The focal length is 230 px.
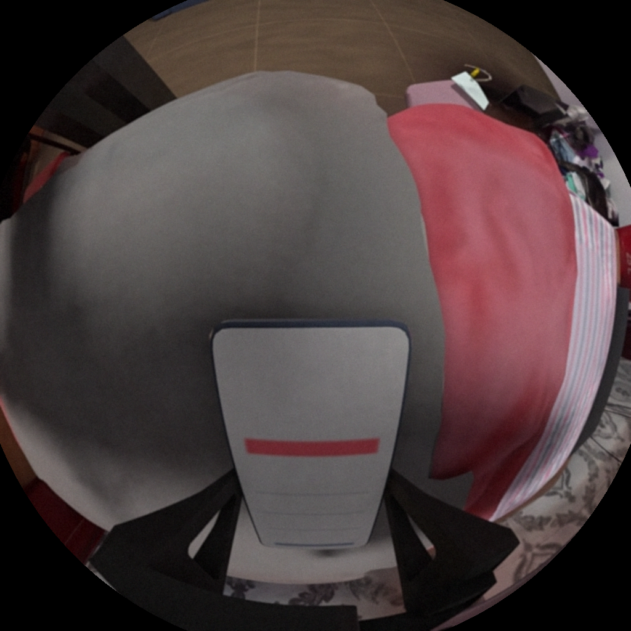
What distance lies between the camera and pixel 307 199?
10.4 centimetres

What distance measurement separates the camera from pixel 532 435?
152 millimetres

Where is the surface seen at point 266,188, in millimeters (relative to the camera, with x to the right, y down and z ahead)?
(-24, -63, 103)

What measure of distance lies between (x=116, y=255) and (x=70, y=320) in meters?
0.079

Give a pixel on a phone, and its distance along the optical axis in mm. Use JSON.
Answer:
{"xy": [299, 394], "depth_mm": 82}

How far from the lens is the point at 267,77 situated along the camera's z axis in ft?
0.296

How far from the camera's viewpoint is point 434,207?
116 mm

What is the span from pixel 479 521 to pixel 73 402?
29.1 centimetres

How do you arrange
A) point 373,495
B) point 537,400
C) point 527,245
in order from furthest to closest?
point 537,400
point 527,245
point 373,495

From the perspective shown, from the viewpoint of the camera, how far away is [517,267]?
0.122 meters

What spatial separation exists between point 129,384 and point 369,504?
0.165 m

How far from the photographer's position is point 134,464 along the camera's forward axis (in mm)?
132

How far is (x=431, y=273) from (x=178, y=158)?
0.156 m

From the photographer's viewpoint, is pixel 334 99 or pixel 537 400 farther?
pixel 537 400

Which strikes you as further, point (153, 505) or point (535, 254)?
point (153, 505)

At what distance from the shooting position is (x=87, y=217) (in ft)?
0.325

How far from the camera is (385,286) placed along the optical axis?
0.113 m

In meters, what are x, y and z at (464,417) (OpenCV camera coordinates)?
(0.113, 0.077, 0.141)
